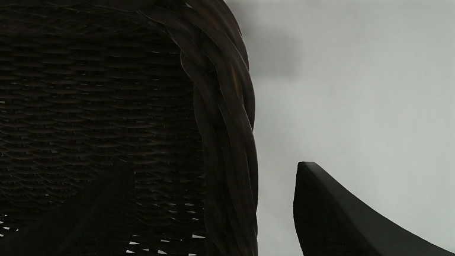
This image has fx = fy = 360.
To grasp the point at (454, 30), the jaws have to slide right.
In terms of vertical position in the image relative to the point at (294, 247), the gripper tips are further up.
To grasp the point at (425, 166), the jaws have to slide right.
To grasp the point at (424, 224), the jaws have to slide right.
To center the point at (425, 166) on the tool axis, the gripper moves 11.7 cm to the right and 3.5 cm down.
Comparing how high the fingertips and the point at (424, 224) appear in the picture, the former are higher.
